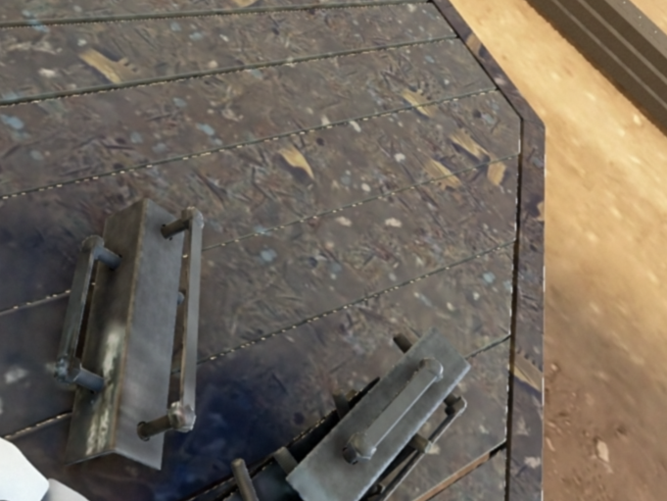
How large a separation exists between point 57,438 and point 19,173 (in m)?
0.164

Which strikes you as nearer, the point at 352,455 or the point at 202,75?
the point at 352,455

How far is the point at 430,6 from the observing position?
2.802ft

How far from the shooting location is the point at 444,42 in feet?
2.722

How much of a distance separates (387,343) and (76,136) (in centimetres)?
23.7

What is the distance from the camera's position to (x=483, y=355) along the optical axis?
0.624 m

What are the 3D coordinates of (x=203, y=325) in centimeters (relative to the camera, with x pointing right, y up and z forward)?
(-7.6, -4.3, 52.2)

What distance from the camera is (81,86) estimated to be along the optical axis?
57.8 centimetres

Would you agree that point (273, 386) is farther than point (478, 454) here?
No

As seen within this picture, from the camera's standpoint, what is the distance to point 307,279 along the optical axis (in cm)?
58.2

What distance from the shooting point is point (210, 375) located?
50.5cm

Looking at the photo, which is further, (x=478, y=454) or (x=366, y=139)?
(x=366, y=139)

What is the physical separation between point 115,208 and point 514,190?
14.07 inches

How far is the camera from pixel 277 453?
44.9 centimetres

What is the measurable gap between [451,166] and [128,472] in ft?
1.267

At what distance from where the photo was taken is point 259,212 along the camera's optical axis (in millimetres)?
594

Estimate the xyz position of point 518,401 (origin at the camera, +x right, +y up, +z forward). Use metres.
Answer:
(0.126, -0.103, 0.616)
